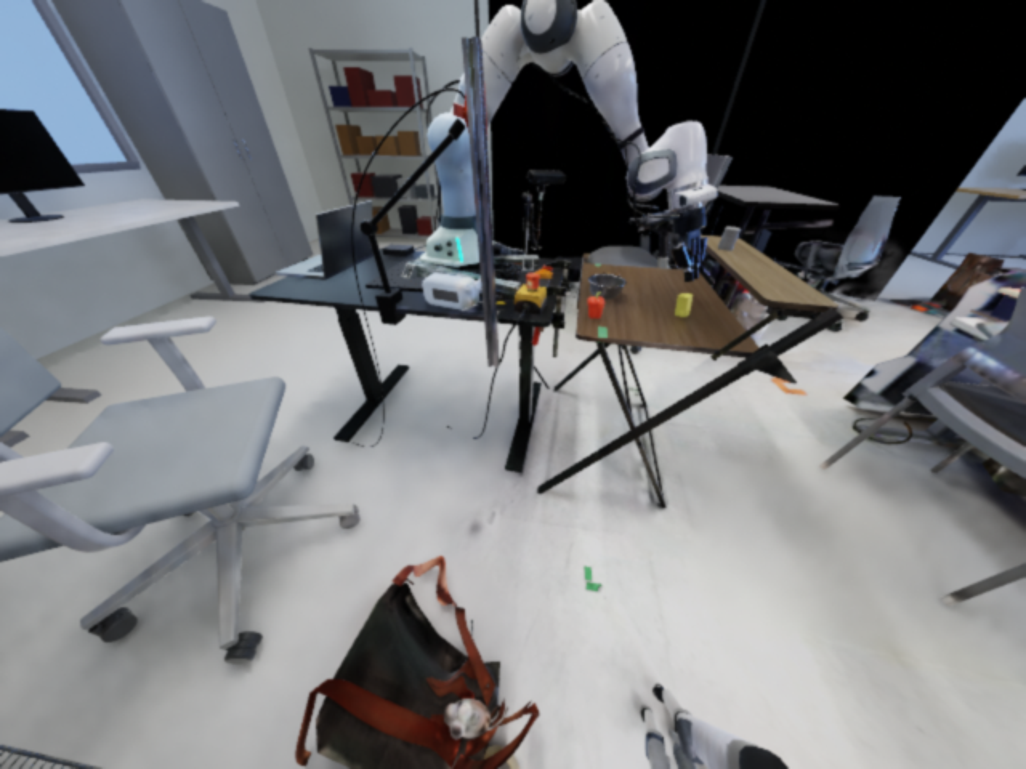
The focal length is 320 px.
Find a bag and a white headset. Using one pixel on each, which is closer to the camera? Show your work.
Bag: pixel (391, 716), depth ≈ 66.5 cm
White headset: pixel (454, 293), depth ≈ 91.3 cm
Depths: 66.5 < 91.3
Closer: bag
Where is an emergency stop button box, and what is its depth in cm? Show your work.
Pixel: (537, 301)
Opposite edges: (530, 274), (530, 313)
Size in the image = 313 − 274 = 39 px
Real size ≈ 10.8 cm
Depth = focal length × real size ÷ size in the image = 320 × 10.8 ÷ 39 = 88.6 cm
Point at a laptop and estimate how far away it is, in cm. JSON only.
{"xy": [340, 237], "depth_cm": 115.3}
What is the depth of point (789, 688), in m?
0.816
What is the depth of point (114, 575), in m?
1.008
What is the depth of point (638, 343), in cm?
82.0
